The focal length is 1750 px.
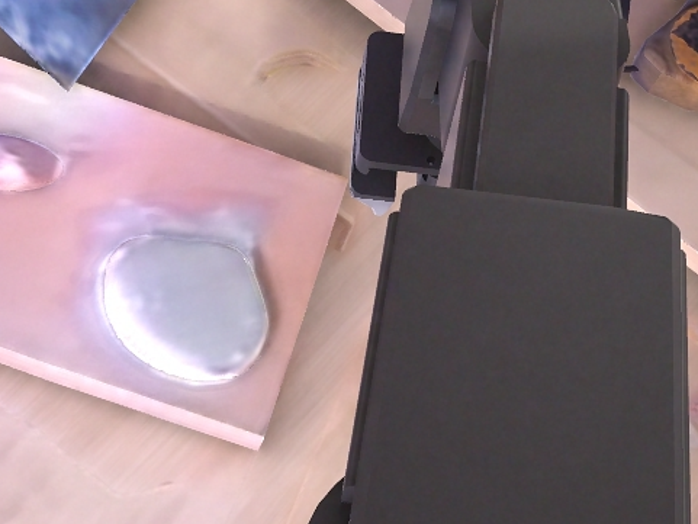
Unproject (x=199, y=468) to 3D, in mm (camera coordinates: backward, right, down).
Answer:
(-863, -74, 102)

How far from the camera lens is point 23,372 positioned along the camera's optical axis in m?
0.866

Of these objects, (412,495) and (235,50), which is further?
(235,50)

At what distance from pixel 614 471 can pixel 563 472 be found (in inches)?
0.50

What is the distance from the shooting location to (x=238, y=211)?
89.5 centimetres

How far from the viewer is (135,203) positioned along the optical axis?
2.908ft

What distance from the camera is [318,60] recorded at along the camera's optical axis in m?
0.965

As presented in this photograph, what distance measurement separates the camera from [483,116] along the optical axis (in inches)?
22.75

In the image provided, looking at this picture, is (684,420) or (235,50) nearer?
(684,420)

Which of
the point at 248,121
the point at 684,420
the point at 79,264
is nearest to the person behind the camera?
the point at 684,420

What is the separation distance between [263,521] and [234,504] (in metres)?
0.017

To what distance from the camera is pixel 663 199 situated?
930mm

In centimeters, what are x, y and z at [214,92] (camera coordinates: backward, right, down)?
(-94.6, -7.3, -9.2)

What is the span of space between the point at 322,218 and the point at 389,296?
1.388ft

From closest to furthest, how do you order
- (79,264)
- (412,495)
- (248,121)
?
(412,495), (79,264), (248,121)

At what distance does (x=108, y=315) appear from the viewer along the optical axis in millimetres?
860

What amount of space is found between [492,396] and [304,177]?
0.466m

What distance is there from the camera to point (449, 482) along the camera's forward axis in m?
0.430

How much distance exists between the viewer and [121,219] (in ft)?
2.892

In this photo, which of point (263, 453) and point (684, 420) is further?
point (263, 453)

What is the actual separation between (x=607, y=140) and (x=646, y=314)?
10.9 cm

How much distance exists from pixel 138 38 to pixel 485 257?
1.635 ft

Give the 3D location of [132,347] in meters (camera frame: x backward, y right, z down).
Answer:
(-0.854, -0.106, 0.042)
